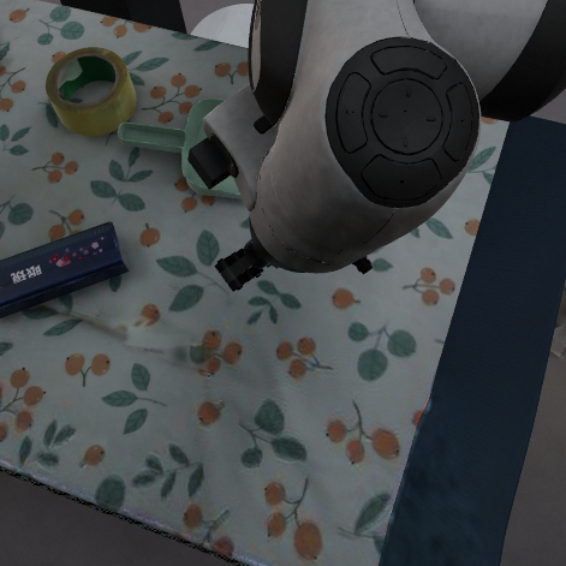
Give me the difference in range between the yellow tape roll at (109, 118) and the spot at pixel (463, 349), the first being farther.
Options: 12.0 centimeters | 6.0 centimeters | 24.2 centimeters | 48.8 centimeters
12.0 centimeters
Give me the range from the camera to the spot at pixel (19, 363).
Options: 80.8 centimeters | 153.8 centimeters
80.8 centimeters
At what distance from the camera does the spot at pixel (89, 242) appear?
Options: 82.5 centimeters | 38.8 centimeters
82.5 centimeters
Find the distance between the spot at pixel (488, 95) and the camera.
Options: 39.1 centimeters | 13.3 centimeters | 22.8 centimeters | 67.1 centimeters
39.1 centimeters
